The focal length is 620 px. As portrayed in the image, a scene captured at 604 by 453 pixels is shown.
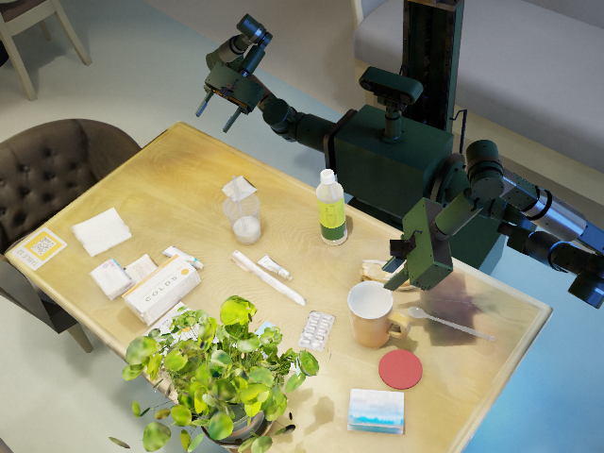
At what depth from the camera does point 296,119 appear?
1795 millimetres

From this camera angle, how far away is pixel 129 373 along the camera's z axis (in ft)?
3.52

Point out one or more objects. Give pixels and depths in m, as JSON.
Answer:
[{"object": "brown cup", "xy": [369, 329], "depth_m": 1.219}, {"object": "qr code card", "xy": [40, 252], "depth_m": 1.567}, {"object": "long white paper packet", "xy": [279, 286], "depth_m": 1.411}, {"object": "green potted plant", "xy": [207, 399], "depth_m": 0.957}, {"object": "red round coaster", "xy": [405, 364], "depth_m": 1.248}]

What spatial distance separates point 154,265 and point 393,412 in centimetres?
67.6

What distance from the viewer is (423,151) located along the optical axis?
1.57 meters

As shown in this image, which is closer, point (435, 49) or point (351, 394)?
point (351, 394)

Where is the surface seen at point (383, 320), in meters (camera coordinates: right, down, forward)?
(0.160, 0.184, 1.204)

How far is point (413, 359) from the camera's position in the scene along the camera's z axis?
1.25m

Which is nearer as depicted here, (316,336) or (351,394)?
(351,394)

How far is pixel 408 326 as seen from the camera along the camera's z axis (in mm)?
1199

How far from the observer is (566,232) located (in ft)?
3.52

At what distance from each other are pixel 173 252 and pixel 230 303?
0.50 meters

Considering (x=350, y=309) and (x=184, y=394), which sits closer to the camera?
(x=184, y=394)

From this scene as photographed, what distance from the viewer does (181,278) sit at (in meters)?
1.40

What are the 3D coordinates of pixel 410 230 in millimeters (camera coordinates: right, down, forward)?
(200, 8, 1140)

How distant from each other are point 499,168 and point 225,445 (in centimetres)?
70.8

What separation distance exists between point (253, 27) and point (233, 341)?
3.347 feet

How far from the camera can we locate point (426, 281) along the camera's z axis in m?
1.07
